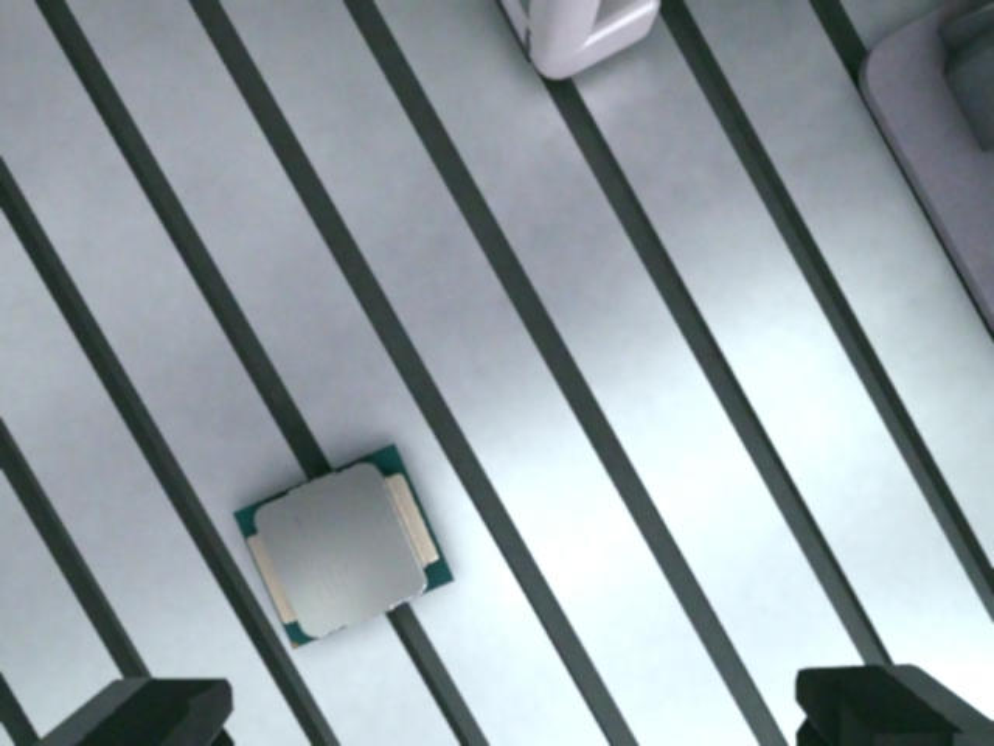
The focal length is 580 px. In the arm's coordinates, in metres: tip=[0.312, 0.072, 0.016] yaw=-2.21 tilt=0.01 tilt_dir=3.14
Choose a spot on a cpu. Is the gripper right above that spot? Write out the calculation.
Cpu: pixel (306, 566)
Spot straight below the gripper: (505, 516)
Gap right in the image: about -0.059 m
Gap up in the image: about -0.009 m
Image right, in the arm's axes = (cos(yaw), sin(yaw)) = (cos(-2.21), sin(-2.21)) = (-0.597, -0.803)
Image up, in the arm's axes = (-sin(yaw), cos(yaw)) = (0.803, -0.597)
Move = gap right * image right + gap up * image up = -0.059 * (-0.597, -0.803) + (-0.009) * (0.803, -0.597) = (0.028, 0.053) m
New position = tip + move = (0.312, 0.072) + (0.028, 0.053) = (0.340, 0.125) m
Distance to move = sqrt(0.028^2 + 0.053^2) = 0.060 m
Lined up (within 0.02 m)? 0.060 >= 0.02, so no
